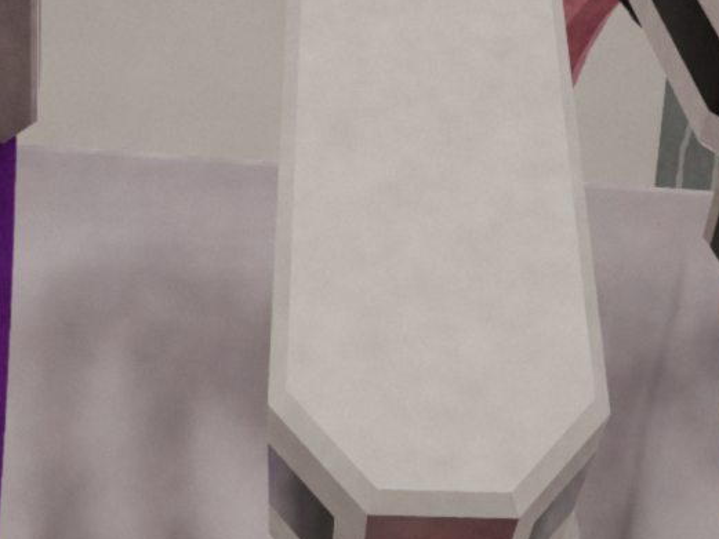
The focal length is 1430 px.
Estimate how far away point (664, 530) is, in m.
0.712
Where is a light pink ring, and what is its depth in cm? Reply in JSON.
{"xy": [413, 116], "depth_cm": 18.1}
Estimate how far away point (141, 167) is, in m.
0.644
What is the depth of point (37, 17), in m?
0.470
